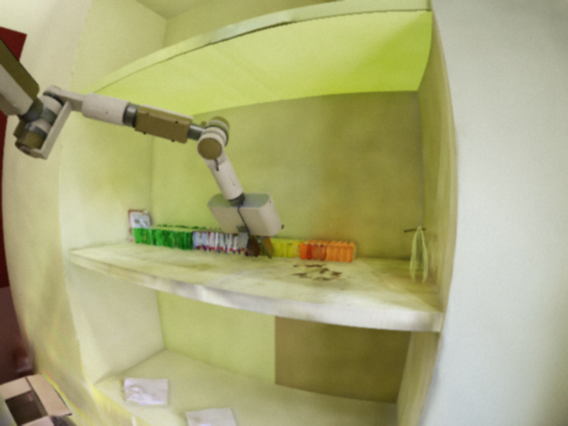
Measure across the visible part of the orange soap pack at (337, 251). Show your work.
Real size ≈ 7.0 cm
Opposite edges: (326, 251), (355, 252)
Apparent size = √((355 - 326)² + (252 - 251)²) = 29 px
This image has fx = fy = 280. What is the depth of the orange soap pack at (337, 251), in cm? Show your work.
Depth = focal length · real size / apparent size = 280 · 7.0 / 29 = 67.6 cm
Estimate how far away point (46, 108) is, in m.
0.387
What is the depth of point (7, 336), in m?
0.904
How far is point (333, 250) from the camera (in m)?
0.655
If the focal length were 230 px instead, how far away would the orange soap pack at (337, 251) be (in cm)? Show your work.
Depth = focal length · real size / apparent size = 230 · 7.0 / 29 = 55.5 cm
